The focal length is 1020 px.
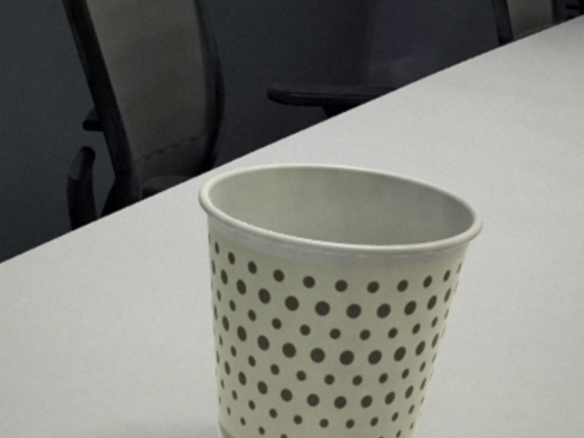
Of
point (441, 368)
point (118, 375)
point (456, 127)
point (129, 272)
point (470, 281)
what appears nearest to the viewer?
point (118, 375)

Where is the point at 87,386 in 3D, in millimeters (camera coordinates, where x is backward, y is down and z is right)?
(-427, 70, -86)

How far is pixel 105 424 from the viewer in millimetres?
398

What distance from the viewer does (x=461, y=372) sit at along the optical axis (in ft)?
1.556

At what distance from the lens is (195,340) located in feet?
1.574

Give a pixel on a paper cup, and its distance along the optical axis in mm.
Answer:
(369, 301), 289 mm

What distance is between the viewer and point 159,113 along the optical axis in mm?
1403

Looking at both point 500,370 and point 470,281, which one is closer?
point 500,370

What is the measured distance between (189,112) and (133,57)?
0.622 ft

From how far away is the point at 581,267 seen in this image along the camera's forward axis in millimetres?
633

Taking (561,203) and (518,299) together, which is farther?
(561,203)

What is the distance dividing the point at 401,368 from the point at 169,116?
116.7 cm

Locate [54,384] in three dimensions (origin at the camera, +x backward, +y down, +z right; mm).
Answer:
(-425, 70, -100)

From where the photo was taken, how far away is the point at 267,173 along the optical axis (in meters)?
0.353

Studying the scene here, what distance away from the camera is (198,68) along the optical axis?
153.9 cm

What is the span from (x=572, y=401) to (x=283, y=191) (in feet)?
0.608

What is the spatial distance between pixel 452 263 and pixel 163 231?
1.139 feet

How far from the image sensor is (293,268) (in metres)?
0.287
